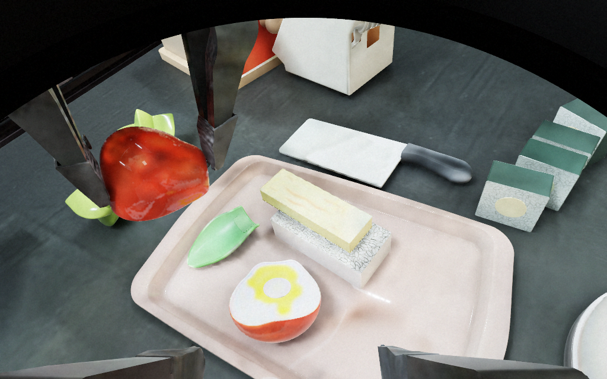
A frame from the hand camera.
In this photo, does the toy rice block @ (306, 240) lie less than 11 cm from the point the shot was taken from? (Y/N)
N
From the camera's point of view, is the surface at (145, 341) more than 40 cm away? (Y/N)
N
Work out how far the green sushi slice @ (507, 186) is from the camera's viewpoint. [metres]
0.235 m
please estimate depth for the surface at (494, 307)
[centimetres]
21.1 cm
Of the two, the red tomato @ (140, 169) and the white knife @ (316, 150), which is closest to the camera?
The red tomato
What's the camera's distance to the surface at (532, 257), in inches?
9.5 in
